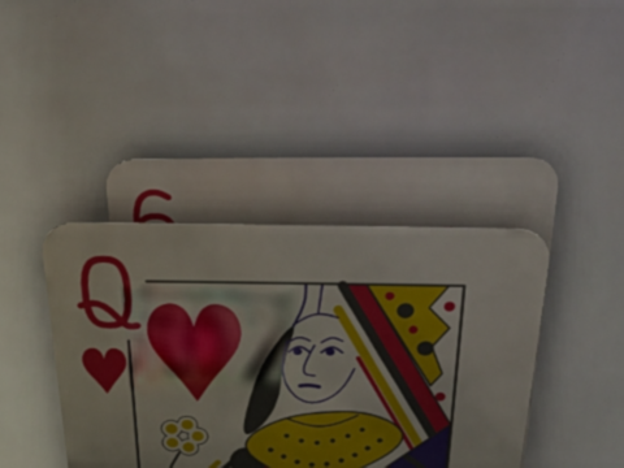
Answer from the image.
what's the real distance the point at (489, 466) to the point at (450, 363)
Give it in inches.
0.6
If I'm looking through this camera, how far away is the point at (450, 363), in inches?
4.0
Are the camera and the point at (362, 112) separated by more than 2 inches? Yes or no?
Yes.
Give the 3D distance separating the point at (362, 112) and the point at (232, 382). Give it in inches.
1.4
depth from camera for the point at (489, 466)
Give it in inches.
4.2
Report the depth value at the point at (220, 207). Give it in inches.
4.2
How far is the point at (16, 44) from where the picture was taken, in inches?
4.0
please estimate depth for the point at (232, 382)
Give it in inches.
4.0
